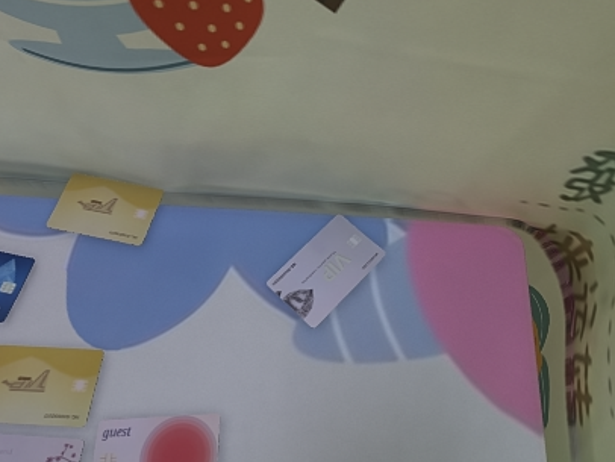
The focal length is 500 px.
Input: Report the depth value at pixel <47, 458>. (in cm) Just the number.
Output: 36.2
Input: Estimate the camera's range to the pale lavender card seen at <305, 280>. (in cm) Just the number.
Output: 40.1
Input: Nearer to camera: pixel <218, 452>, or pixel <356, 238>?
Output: pixel <218, 452>
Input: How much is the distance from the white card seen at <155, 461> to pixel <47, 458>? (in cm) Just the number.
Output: 7.5
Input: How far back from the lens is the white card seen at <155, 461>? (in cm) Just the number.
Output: 35.5
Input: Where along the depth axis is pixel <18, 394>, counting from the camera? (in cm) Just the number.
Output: 38.2
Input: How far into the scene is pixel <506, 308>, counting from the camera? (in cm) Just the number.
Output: 38.1
